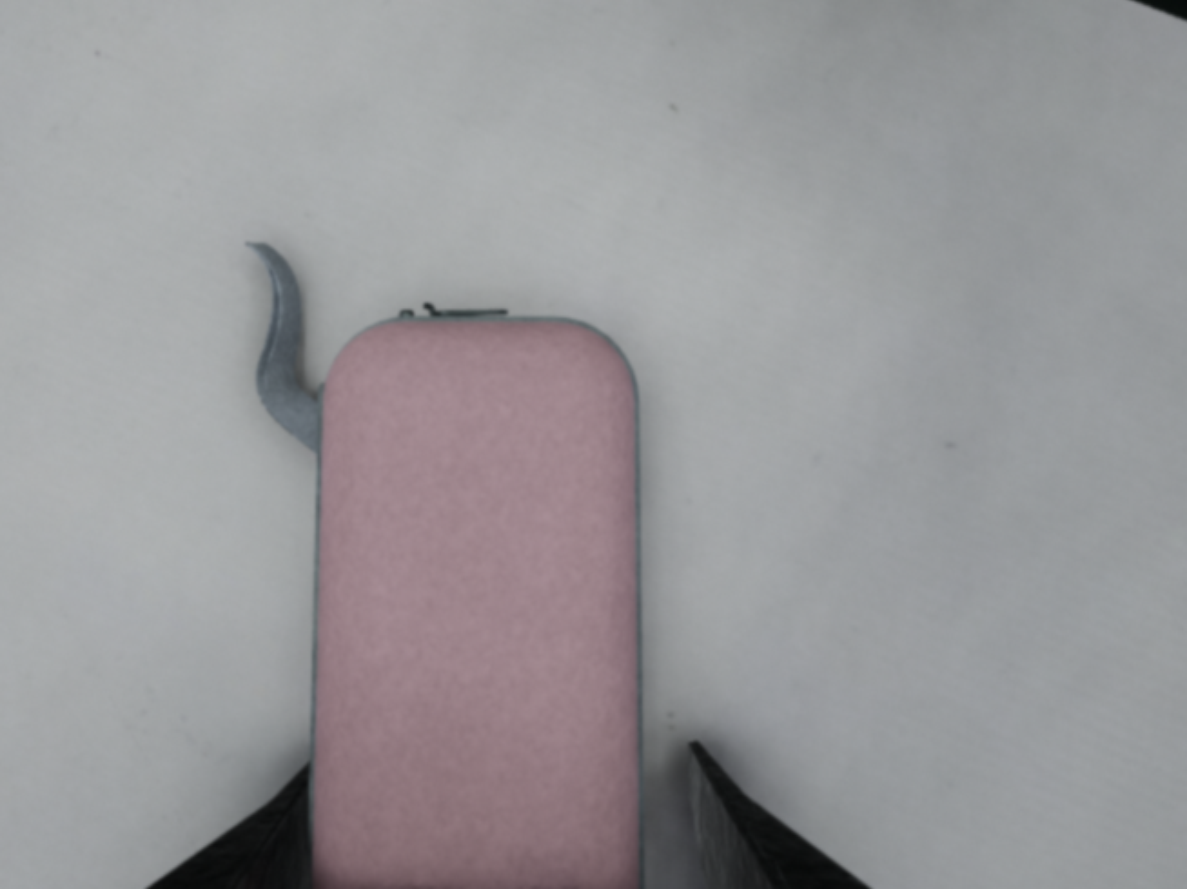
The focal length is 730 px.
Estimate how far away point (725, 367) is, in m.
0.205
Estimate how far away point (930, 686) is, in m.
0.199
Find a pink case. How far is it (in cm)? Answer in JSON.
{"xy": [441, 759], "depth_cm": 14.1}
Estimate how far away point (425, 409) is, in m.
0.147
